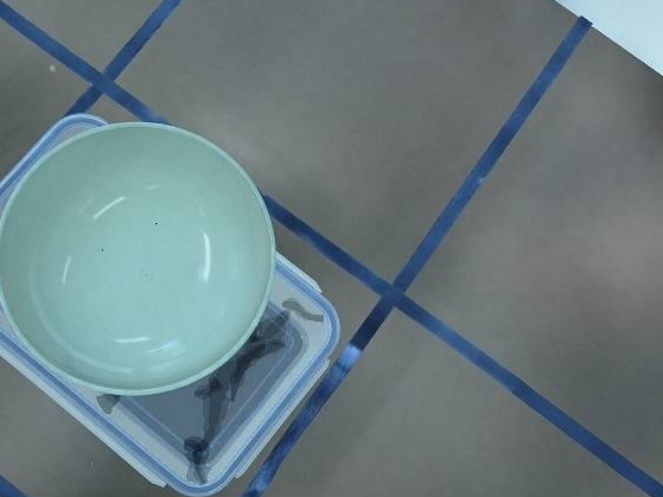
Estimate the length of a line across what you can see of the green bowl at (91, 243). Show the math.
Physical size ≈ 13.5 cm
Edge pixels: (135, 122), (135, 395)
Size in the image = 395 - 122 = 273 px
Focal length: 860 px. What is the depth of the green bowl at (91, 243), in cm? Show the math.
Depth = focal length * physical size / size in the image = 860 * 13.5 / 273 = 42.5 cm
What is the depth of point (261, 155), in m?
0.565
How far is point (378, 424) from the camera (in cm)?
53.7
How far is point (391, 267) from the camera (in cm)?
55.7
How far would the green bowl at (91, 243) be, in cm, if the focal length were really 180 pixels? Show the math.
Depth = focal length * physical size / size in the image = 180 * 13.5 / 273 = 8.9 cm
